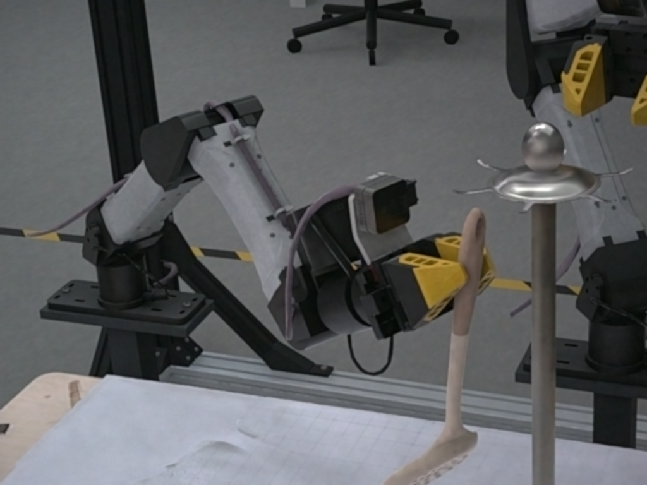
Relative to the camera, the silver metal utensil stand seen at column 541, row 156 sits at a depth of 1.0 m.
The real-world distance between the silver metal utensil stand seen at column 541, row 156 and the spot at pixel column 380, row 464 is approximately 0.5 m.
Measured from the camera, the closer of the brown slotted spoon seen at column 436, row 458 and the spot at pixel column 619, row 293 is the brown slotted spoon seen at column 436, row 458.
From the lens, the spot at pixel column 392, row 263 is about 1.1 m away.
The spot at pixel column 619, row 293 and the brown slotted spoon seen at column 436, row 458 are 0.3 m apart.
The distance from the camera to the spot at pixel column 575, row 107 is 1.2 m.
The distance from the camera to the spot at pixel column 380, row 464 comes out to 1.4 m.
